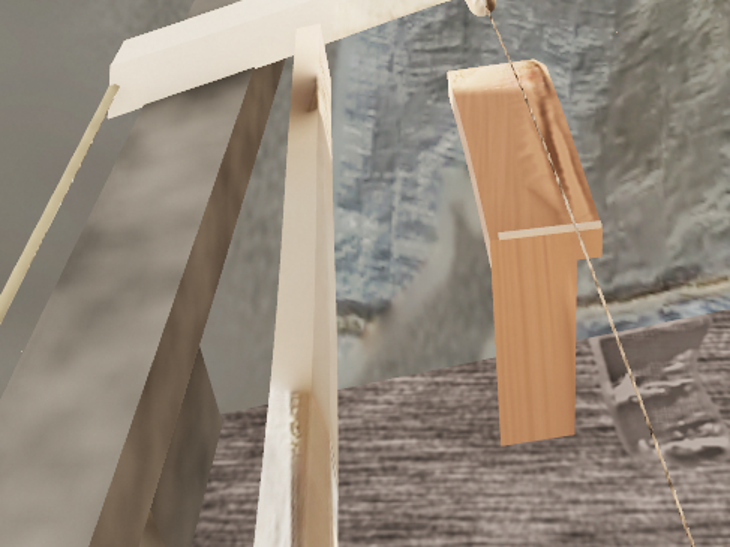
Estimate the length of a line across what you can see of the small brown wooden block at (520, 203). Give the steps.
True size ≈ 21.0 cm
Opposite edges: (500, 64), (556, 437)
Size in pixels = sqrt((556 - 500)^2 + (437 - 64)^2) = 377 px
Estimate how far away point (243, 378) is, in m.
1.582
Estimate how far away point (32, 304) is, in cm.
133.3
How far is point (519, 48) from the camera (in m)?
1.084
